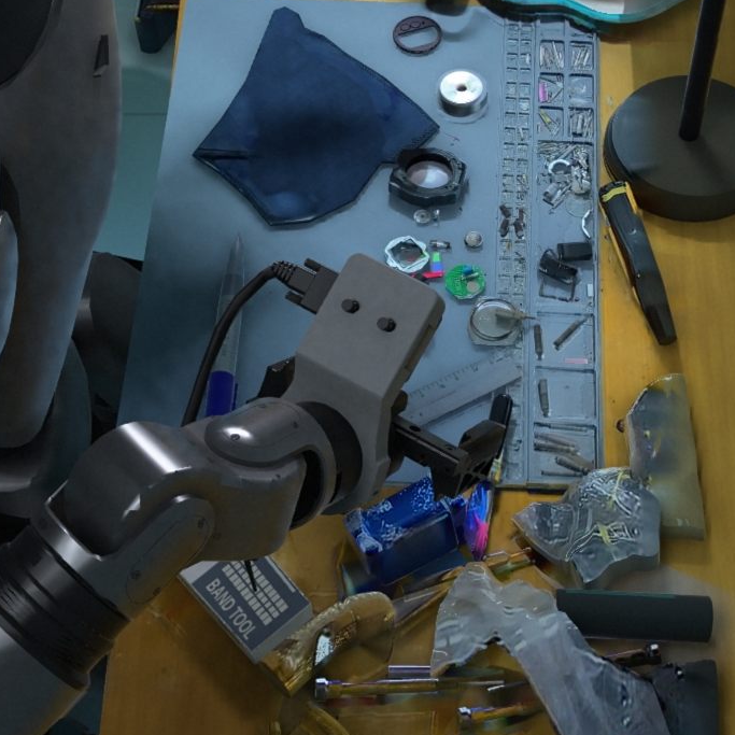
The distance from the translucent plastic bag located at (x=659, y=467) to the desk lamp located at (x=696, y=152) is 23.0 cm.
The straight-line distance between the dark navy cloth located at (x=313, y=99) and the surface at (x=33, y=43) is 41.6 cm.
The desk lamp located at (x=696, y=152) is at a depth of 102.7 cm.
The image puts the translucent plastic bag located at (x=659, y=467) at a depth of 91.3 cm.
In this photo, of the surface at (x=33, y=43) and the dark navy cloth located at (x=313, y=99), the one closer to the camera is the surface at (x=33, y=43).
Of the surface at (x=26, y=304) and the surface at (x=480, y=179), the one sitting further away is the surface at (x=480, y=179).
